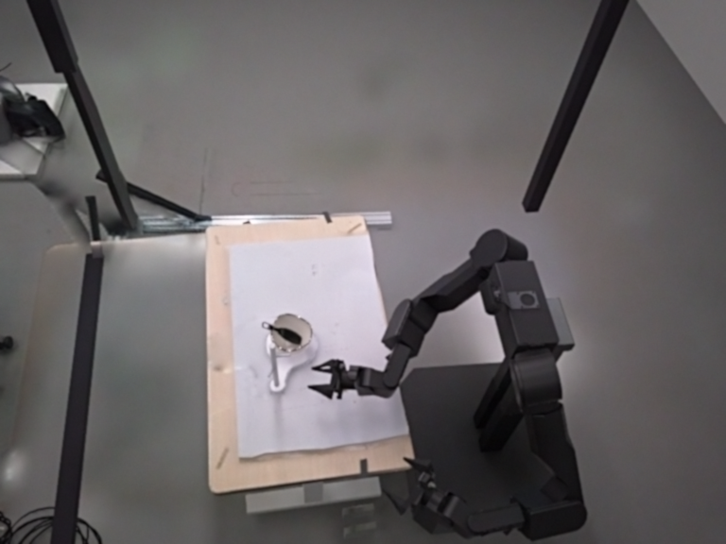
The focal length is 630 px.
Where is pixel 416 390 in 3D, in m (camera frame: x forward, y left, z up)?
(2.537, -0.215, -0.477)

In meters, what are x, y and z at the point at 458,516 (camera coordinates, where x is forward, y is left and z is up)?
(1.579, -0.240, -0.611)

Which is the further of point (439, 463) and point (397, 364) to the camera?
point (439, 463)

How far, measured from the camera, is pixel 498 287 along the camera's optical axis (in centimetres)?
164.0

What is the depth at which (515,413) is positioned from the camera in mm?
2121

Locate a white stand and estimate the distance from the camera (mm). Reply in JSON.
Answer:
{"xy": [279, 382], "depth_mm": 1960}

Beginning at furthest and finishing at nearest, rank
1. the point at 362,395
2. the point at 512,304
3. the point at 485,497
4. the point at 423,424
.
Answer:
the point at 423,424 → the point at 485,497 → the point at 362,395 → the point at 512,304

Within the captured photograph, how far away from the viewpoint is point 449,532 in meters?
2.413

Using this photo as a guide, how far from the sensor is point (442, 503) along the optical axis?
5.319 ft

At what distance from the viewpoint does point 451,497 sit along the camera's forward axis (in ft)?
5.290

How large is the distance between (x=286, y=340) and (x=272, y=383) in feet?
0.469

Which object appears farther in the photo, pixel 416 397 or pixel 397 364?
pixel 416 397

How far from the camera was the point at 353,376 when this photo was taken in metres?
1.838

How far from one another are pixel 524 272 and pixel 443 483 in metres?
0.995

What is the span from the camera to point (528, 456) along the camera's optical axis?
2.404 metres

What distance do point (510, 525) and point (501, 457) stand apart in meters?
0.824

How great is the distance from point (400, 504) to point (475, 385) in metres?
1.043

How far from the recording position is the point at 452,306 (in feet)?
6.327
